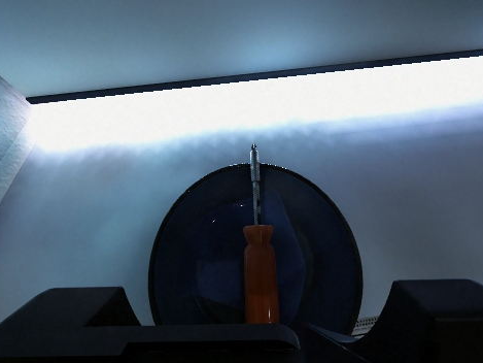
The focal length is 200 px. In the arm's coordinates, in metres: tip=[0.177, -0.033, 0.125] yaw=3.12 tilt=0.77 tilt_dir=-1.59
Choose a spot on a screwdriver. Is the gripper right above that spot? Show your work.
Screwdriver: pixel (263, 296)
Spot straight below the gripper: (258, 323)
Offset right in the picture ≈ 0.005 m
Offset up in the picture ≈ 0.019 m
Picture right, in the arm's axes = (cos(yaw), sin(yaw)) = (cos(3.12), sin(3.12)) = (-1.000, 0.022)
Picture up, in the arm's axes = (-sin(yaw), cos(yaw)) = (-0.022, -1.000)
Move = offset right × picture right + offset up × picture up = 0.005 × (-1.000, 0.022) + 0.019 × (-0.022, -1.000) = (-0.005, -0.019) m
Goal = tip + move = (0.177, -0.033) + (-0.005, -0.019) = (0.172, -0.052) m
Distance to move = √((-0.005)² + (-0.019)²) = 0.01965 m
Lined up (within 0.02 m)? 0.01965 < 0.02, so yes
